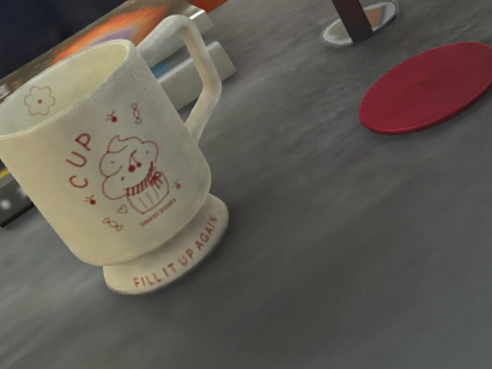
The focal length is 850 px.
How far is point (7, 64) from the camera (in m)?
1.196
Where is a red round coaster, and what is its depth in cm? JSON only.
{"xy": [413, 90], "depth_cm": 48.7}
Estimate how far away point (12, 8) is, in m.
1.211
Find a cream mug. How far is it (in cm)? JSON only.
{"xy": [56, 129], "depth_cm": 39.3}
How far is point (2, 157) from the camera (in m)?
0.414
